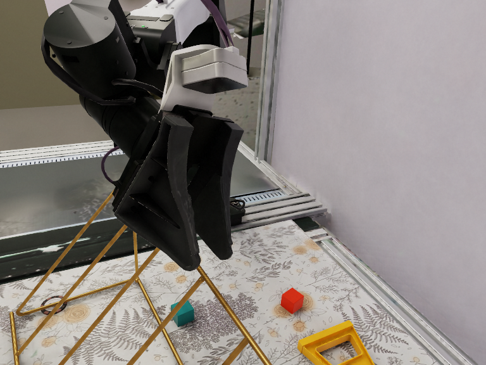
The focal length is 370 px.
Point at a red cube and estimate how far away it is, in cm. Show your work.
Position in the image: (292, 304)
Endpoints: (285, 309), (298, 292)
Apparent size = √((298 − 285)² + (309 − 292)²) = 21 px
Physical size ≈ 3.5 cm
Distance from the camera = focal length × physical size ÷ apparent size = 370 × 3.5 ÷ 21 = 61.7 cm
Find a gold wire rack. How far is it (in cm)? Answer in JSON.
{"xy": [262, 355], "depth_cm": 30.0}
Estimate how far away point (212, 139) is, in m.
0.352
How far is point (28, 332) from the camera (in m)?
0.554
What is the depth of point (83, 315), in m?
0.588
